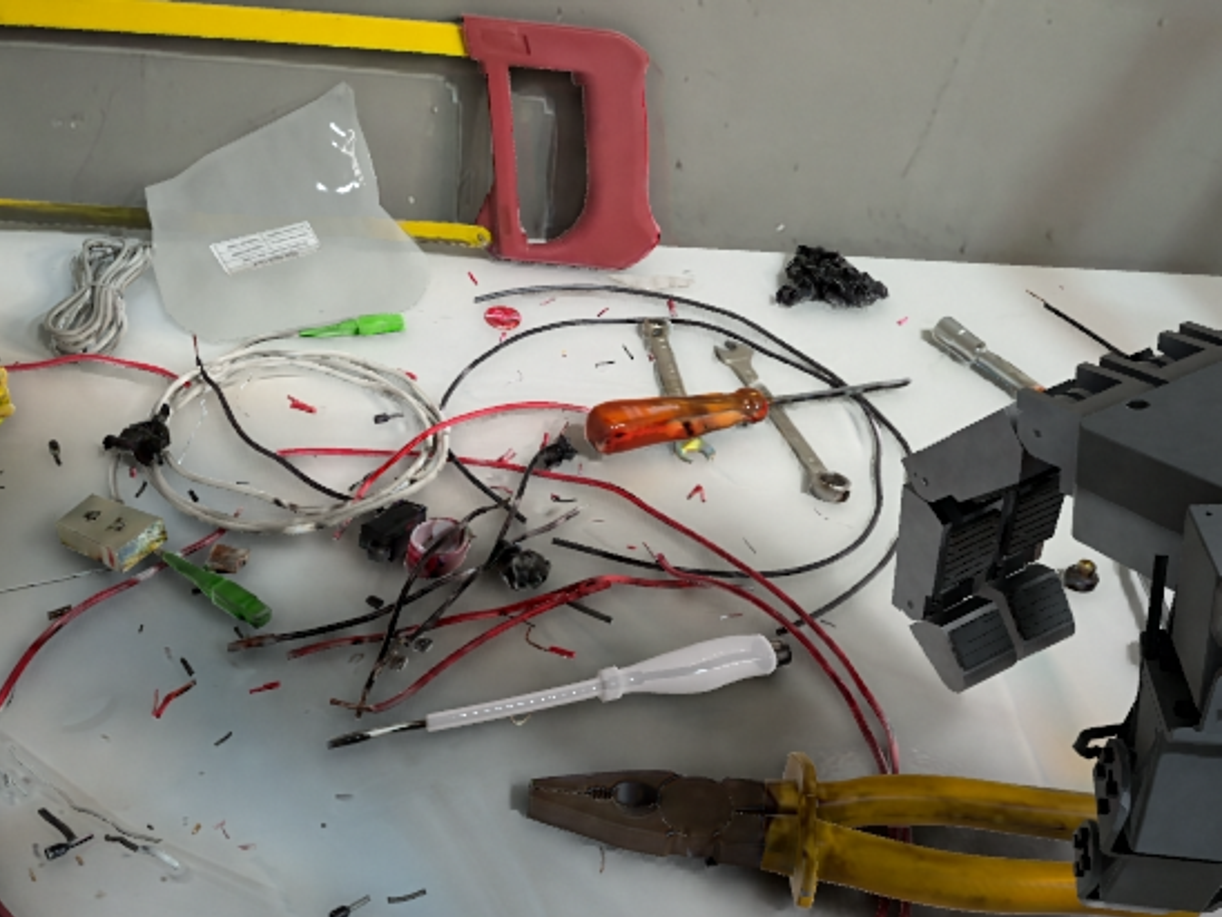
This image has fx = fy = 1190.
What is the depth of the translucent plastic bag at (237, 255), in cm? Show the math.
Physical size: about 14.4 cm
Edges: (160, 291), (378, 193)
Size in pixels = sqrt((378 - 160)^2 + (291 - 193)^2) = 239 px
Distance from the camera = focal length * physical size / size in pixels = 1190 * 14.4 / 239 = 71.7 cm
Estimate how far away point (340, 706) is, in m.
0.454
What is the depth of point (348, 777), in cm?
43.0
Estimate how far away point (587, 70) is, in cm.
66.8
